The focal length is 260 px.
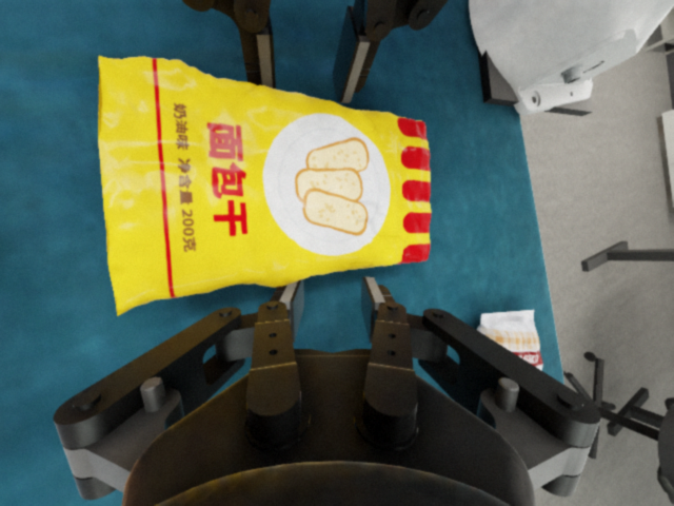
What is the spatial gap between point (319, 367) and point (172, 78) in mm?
127

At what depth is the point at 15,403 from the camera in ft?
0.415

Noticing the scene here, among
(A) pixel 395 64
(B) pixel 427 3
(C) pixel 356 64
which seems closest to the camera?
(B) pixel 427 3

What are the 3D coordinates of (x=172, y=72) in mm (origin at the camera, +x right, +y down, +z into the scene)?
(-68, -74, 106)

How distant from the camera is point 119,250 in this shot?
0.099m

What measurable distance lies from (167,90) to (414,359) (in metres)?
0.243

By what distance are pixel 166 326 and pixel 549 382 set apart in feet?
0.589

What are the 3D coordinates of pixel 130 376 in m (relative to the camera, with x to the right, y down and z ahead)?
(-0.058, 0.035, 0.073)

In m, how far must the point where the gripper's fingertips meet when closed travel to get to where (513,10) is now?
0.303

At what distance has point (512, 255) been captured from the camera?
11.15 inches

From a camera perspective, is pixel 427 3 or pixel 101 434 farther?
pixel 427 3

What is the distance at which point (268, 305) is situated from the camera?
112 mm

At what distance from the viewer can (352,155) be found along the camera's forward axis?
5.63 inches

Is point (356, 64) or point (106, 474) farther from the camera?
point (356, 64)

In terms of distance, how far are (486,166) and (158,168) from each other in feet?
0.938

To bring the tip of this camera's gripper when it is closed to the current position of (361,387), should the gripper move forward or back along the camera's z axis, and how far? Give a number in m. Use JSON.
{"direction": "back", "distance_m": 0.083}

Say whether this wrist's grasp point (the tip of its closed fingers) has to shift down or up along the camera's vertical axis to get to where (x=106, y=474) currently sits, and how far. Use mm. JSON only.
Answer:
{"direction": "down", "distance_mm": 26}

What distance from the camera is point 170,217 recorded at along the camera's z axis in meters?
0.106

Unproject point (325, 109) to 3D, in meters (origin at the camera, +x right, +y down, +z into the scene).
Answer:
(-0.006, -0.075, 0.134)

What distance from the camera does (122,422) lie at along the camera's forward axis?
6.6cm

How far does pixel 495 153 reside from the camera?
0.275 metres

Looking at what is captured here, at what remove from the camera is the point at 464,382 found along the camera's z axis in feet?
0.296

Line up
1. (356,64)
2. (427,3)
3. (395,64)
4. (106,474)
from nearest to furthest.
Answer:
(106,474)
(427,3)
(356,64)
(395,64)

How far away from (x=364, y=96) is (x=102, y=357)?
0.248m

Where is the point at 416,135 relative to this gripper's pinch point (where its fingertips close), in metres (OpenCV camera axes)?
(0.053, -0.099, 0.008)

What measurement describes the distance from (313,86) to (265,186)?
0.116 m

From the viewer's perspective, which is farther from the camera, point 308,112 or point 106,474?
point 308,112
